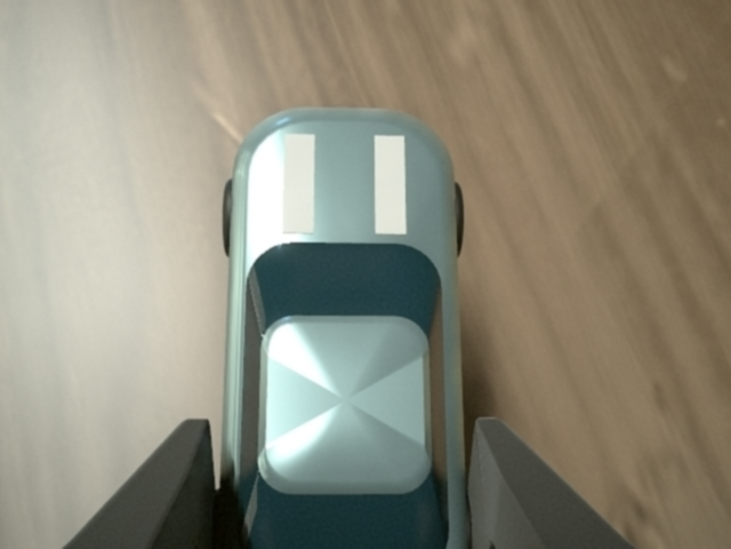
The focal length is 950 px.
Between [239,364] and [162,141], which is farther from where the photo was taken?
[162,141]

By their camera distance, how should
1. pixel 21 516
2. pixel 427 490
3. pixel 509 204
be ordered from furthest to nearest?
pixel 509 204
pixel 21 516
pixel 427 490

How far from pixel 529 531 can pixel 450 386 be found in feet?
0.115

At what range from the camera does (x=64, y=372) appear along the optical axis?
16.3 centimetres

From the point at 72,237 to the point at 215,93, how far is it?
3.8 centimetres

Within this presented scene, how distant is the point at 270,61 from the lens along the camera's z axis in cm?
18.4

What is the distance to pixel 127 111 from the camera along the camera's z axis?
0.179 metres

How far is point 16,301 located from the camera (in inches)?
6.56

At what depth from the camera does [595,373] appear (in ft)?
0.548

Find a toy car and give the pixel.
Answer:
[363,407]

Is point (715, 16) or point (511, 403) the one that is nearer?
point (511, 403)

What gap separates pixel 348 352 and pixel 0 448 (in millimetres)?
78

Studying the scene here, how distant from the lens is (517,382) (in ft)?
0.545

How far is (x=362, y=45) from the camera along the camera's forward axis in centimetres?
18.6

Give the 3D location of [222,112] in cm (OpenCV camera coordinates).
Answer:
(-2.7, -3.1, 18.0)

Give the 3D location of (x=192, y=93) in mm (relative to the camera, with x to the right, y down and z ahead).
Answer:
(-33, -34, 181)

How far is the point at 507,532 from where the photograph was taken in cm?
9.3

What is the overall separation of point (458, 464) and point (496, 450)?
16 millimetres
